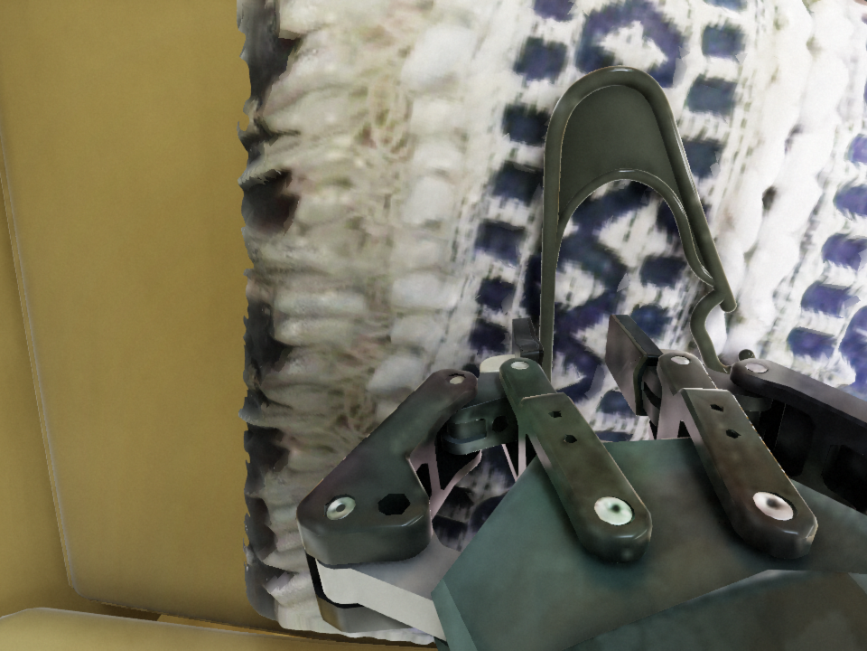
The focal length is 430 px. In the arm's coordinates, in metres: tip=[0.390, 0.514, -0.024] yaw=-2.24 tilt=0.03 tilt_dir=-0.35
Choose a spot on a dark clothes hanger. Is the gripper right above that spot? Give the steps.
Dark clothes hanger: at (617, 112)
Spot straight below the gripper: (559, 325)
Error right in the image ~ 0.016 m
Error up in the image ~ 0.083 m
Image right, in the arm's axes = (cos(yaw), sin(yaw)) = (cos(-2.24), sin(-2.24)) = (-0.620, -0.784)
Image up, in the arm's axes = (-sin(yaw), cos(yaw)) = (0.784, -0.620)
Move = error right * image right + error up * image up = 0.016 * (-0.620, -0.784) + 0.083 * (0.784, -0.620) = (0.055, -0.064) m
Goal = tip + move = (0.390, 0.514) + (0.055, -0.064) = (0.445, 0.450) m
Length of the move = sqrt(0.055**2 + (-0.064)**2) = 0.084 m
Lined up (within 0.02 m)? 0.084 >= 0.02, so no
